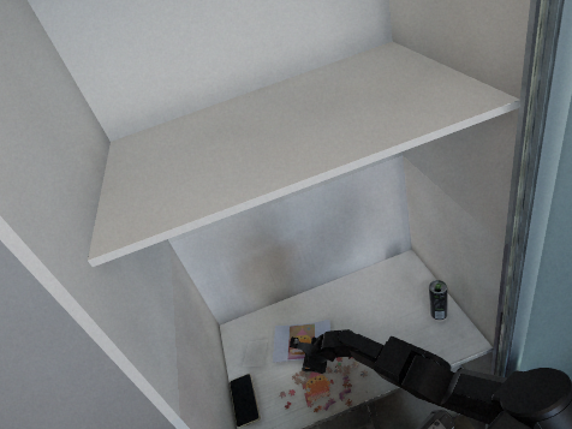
> For this image, determine the depth of the translucent plastic sheet seen at (258, 356). [metres] Leave out the unit.
1.47
> The spot at pixel (35, 373) further away than the spot at pixel (85, 237)? (Y/N)
Y
> Is the spot at pixel (28, 302) farther from the camera than the spot at pixel (476, 256)? (Y/N)
Y
> From the camera, how far is the black smartphone seen at (250, 411) (metres)? Leave out the unit.
1.31
> I need to know which of the spot at pixel (33, 149) and the spot at pixel (393, 172) is farther from the camera.
spot at pixel (393, 172)
